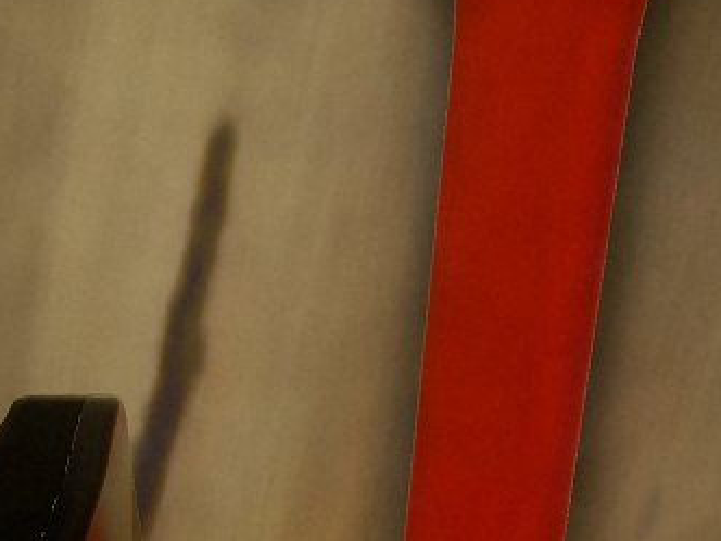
Seen from the camera, the point at (502, 485) lies at a depth of 0.166 m.
The point at (465, 376) sits 0.162 m from the camera.
Measured from the camera, the point at (544, 413) is 0.164 m away.
From where the picture was taken, the point at (494, 416) is about 0.163 m away.
Looking through the camera, the point at (463, 368) is about 0.162 m away.
The point at (502, 485) and the point at (535, 105) are 0.048 m apart.
The actual distance between the point at (472, 274) and the point at (465, 376) is close to 0.013 m.
The point at (463, 368) and the point at (544, 413) sit about 0.012 m from each other.
